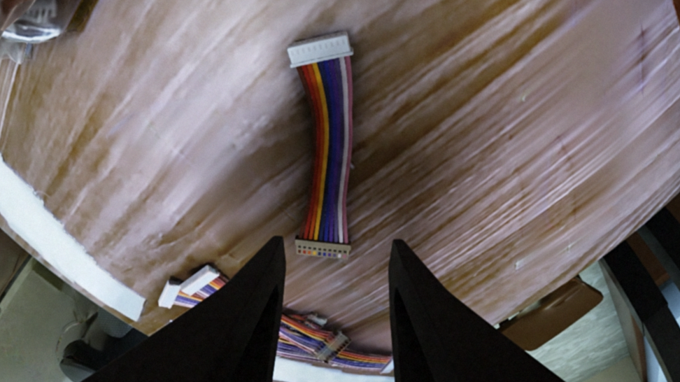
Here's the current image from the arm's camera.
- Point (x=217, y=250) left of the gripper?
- Yes.
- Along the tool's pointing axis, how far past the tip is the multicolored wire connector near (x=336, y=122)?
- Approximately 4.6 centimetres.
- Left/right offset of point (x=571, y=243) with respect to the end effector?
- 14.1 centimetres right.
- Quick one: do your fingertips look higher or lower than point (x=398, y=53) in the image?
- Lower.
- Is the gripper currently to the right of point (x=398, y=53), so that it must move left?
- No.
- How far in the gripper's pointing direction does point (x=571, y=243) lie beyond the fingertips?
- Approximately 5.2 centimetres.
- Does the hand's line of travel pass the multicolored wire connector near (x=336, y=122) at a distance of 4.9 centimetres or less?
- Yes.
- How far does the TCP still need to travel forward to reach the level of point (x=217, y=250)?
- Approximately 4.9 centimetres.
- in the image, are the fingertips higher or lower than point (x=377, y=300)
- Higher.
